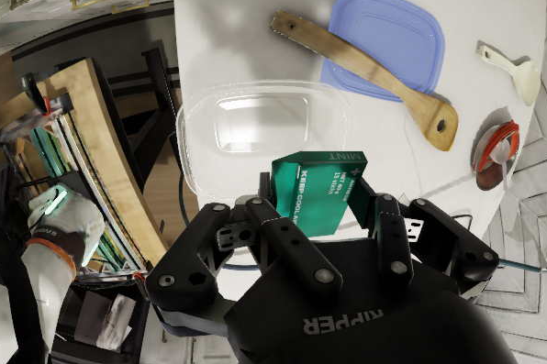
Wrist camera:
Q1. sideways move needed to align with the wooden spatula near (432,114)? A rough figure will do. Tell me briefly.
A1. Just about 19 centimeters right.

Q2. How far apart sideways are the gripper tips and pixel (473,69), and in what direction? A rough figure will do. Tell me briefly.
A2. My estimate is 27 centimeters right.

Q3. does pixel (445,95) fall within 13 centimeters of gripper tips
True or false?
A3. false

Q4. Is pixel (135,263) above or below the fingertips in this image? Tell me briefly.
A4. In the image, pixel (135,263) is below the fingertips.

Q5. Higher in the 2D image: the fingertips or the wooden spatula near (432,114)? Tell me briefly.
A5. The wooden spatula near (432,114) is higher in the 2D image.

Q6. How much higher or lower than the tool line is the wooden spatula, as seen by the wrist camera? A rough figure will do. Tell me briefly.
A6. Looks like 3 centimeters up.

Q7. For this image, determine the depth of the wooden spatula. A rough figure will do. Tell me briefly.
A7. I'd say 27 centimeters.

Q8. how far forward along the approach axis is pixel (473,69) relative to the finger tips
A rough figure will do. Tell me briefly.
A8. Approx. 14 centimeters.

